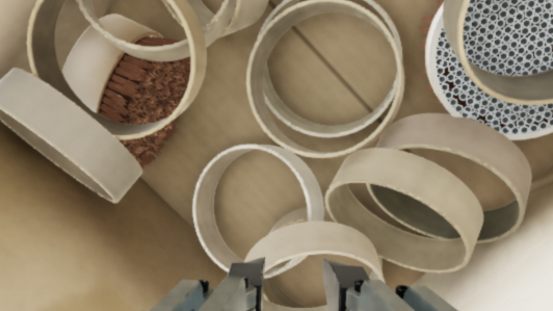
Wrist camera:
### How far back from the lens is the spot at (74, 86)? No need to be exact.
approx. 29cm

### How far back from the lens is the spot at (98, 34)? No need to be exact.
approx. 30cm

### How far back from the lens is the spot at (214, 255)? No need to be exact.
approx. 35cm

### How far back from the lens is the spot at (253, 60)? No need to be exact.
approx. 30cm

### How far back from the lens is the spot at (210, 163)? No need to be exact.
approx. 35cm

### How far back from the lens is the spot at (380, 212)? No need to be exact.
approx. 36cm

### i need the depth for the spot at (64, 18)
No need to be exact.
approx. 33cm

